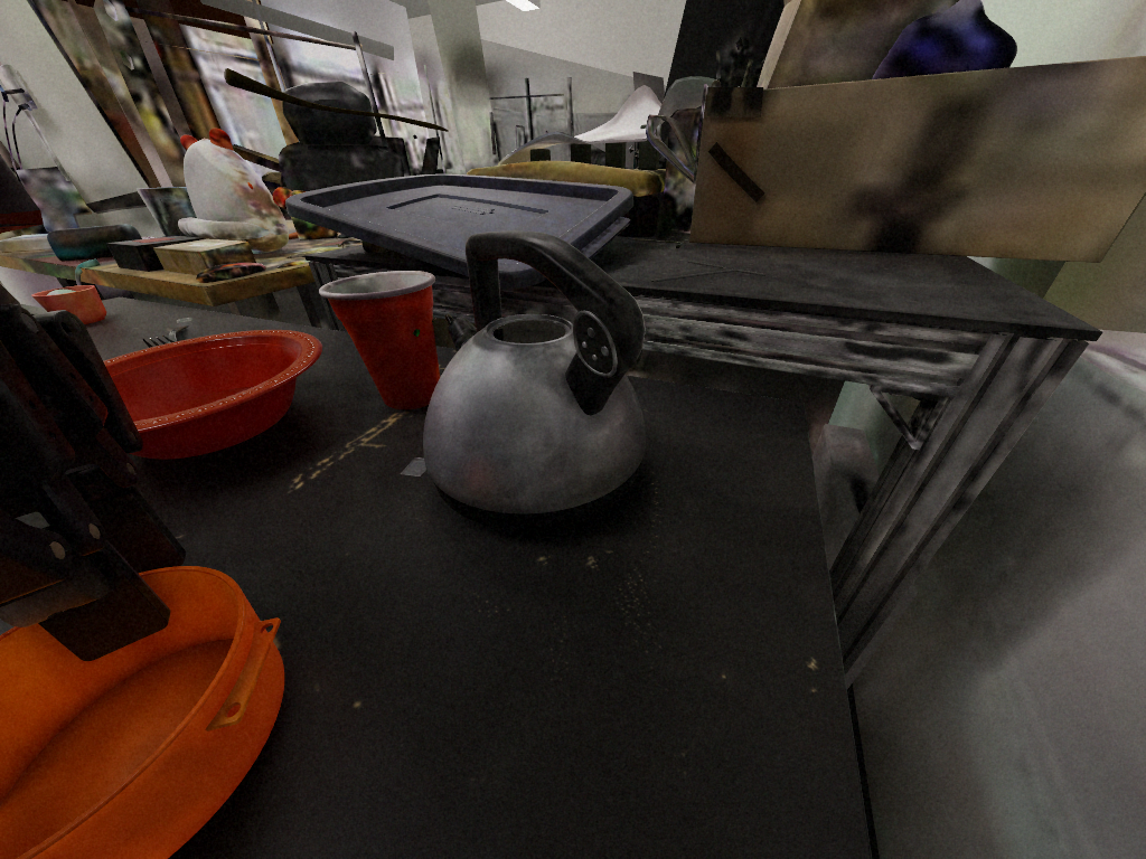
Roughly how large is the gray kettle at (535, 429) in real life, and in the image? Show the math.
Physical span ≈ 13.9 cm
Edges: (517, 530), (570, 245)
Apparent span = √((570 - 517)² + (530 - 245)²) = 290 px
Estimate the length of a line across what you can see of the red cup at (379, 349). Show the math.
Physical span ≈ 10.2 cm
Edges: (376, 273), (382, 398)
Apparent span = √((382 - 376)² + (398 - 273)²) = 125 px
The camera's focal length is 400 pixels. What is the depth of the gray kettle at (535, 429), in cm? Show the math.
Distance from the camera = focal length × physical span / apparent span = 400 × 13.9 / 290 = 19.2 cm
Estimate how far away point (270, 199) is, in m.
0.815
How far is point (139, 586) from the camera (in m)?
0.133
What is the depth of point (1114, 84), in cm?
35.1
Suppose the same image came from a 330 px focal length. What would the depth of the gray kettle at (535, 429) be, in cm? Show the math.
Distance from the camera = focal length × physical span / apparent span = 330 × 13.9 / 290 = 15.8 cm
